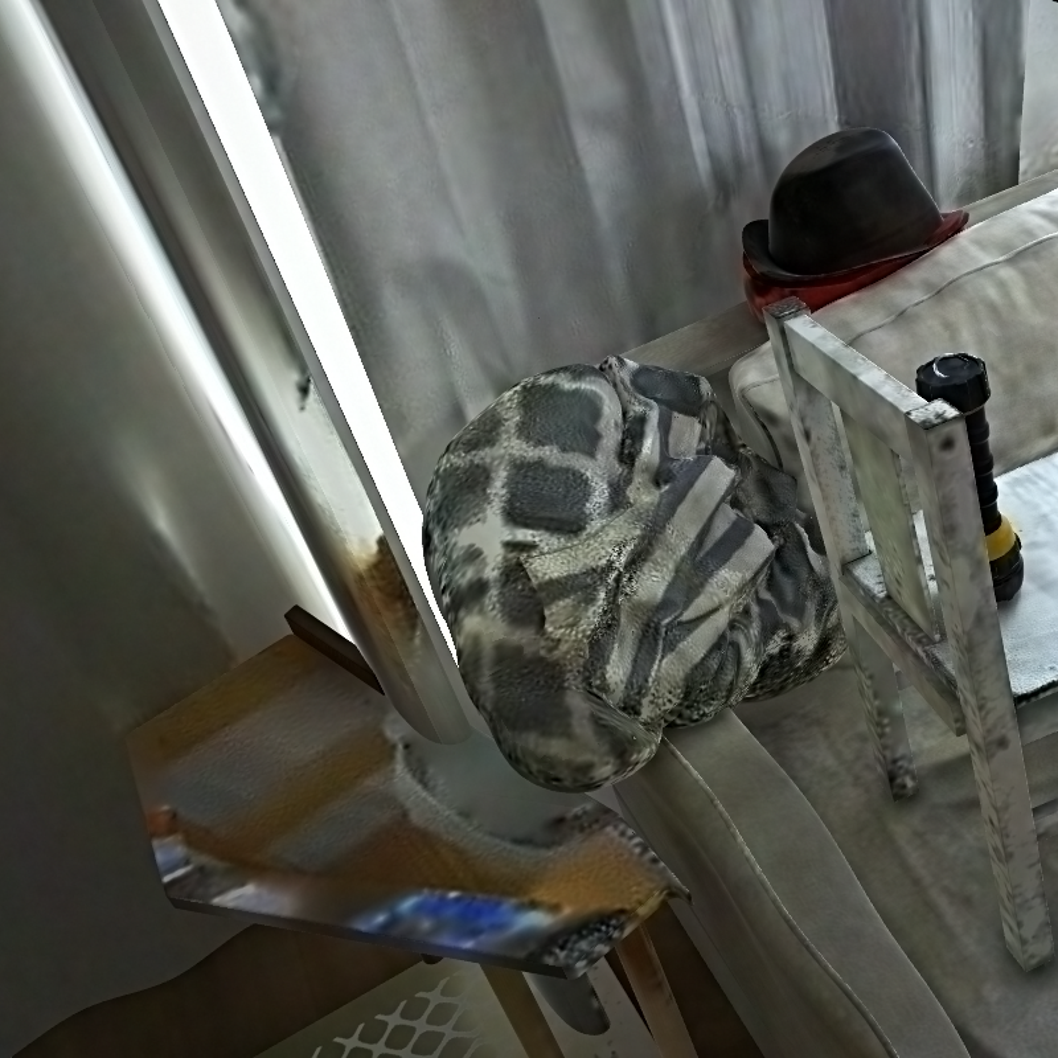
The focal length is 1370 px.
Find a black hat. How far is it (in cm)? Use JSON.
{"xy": [844, 193], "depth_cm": 137.4}
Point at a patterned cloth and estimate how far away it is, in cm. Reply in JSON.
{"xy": [677, 569], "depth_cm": 121.6}
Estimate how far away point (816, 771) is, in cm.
142.3
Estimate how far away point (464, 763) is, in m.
1.293
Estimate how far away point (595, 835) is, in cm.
117.9
